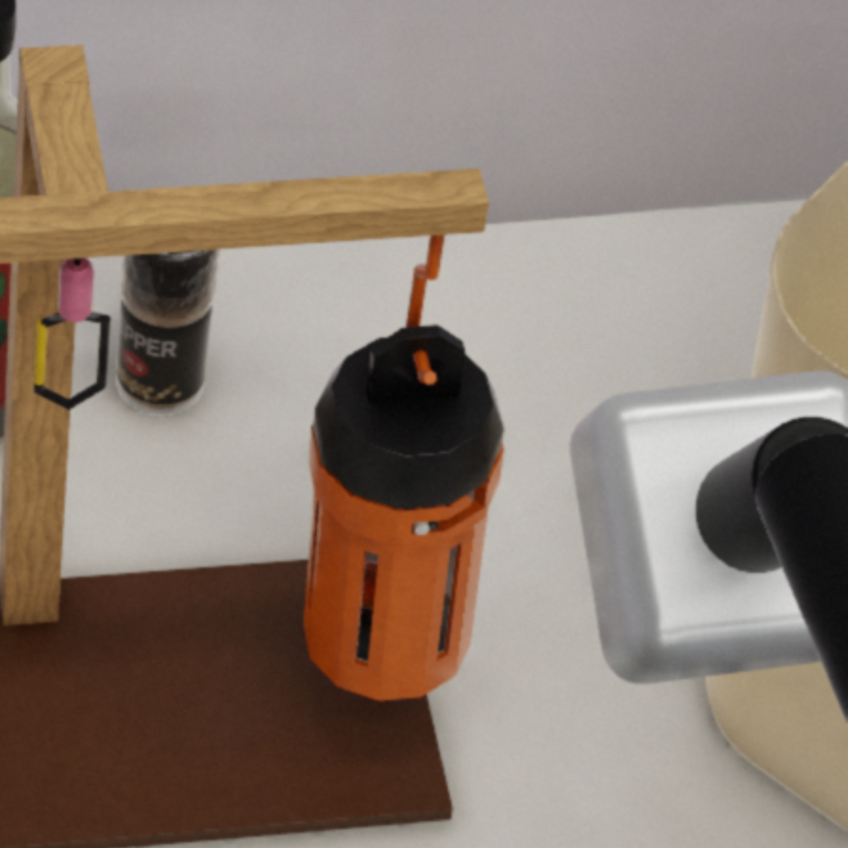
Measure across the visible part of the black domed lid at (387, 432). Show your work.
Actual span ≈ 7.3 cm
Edge pixels: (320, 462), (491, 387)
Apparent span = √((491 − 320)² + (462 − 387)²) = 187 px
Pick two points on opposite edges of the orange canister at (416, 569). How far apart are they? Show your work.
Actual span ≈ 7.0 cm
Edge pixels: (309, 559), (479, 576)
Apparent span = √((479 − 309)² + (576 − 559)²) = 171 px
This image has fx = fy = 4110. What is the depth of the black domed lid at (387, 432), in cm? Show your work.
Depth = focal length × actual span / apparent span = 4110 × 7.3 / 187 = 160.4 cm
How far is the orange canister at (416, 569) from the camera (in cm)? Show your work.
Depth = focal length × actual span / apparent span = 4110 × 7.0 / 171 = 168.2 cm
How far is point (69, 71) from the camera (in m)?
1.535
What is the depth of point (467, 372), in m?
1.608
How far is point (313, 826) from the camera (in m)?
1.723
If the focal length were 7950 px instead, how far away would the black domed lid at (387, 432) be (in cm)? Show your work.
Depth = focal length × actual span / apparent span = 7950 × 7.3 / 187 = 310.3 cm
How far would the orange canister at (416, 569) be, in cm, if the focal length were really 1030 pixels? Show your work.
Depth = focal length × actual span / apparent span = 1030 × 7.0 / 171 = 42.2 cm
